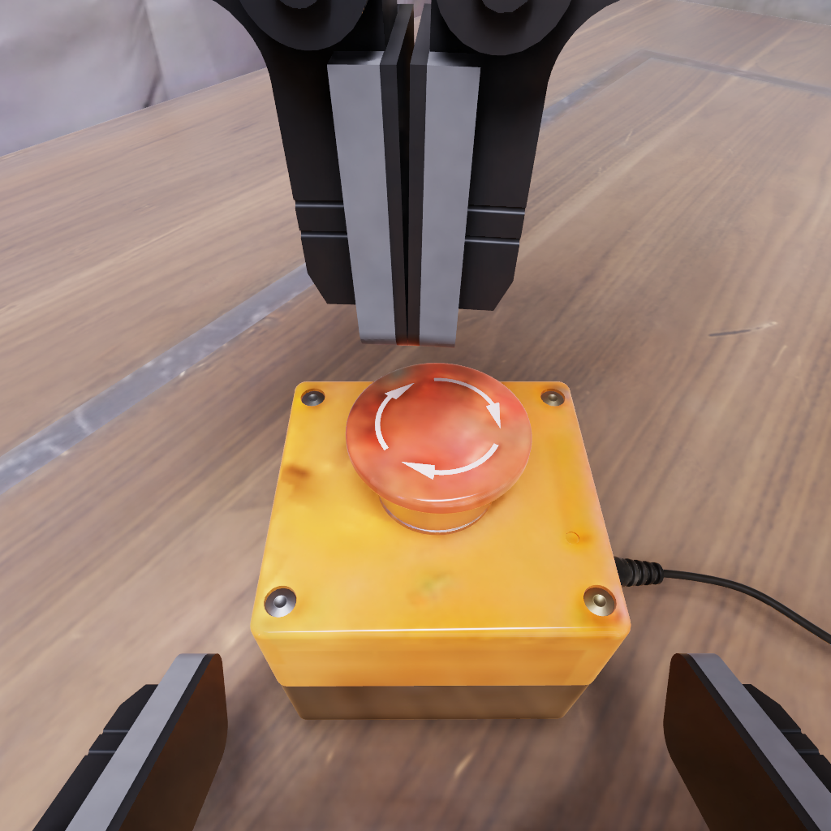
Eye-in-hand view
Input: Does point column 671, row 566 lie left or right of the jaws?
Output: Right
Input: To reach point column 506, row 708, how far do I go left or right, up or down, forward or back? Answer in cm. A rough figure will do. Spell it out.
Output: Two centimetres to the right, three centimetres down and three centimetres forward
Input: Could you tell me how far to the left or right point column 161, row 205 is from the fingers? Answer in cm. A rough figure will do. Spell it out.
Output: Sixteen centimetres to the left
